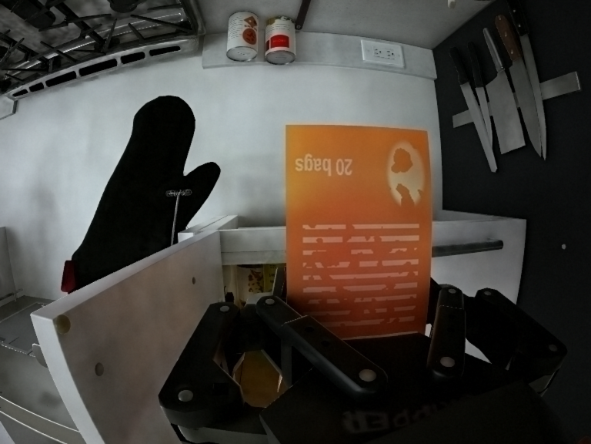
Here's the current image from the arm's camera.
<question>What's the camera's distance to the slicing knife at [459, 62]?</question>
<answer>0.535 m.</answer>
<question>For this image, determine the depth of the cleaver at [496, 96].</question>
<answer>0.446 m.</answer>
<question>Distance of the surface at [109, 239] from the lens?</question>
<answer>0.307 m.</answer>
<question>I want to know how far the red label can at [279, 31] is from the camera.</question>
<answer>0.553 m.</answer>
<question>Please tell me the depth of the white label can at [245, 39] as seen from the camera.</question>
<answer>0.527 m.</answer>
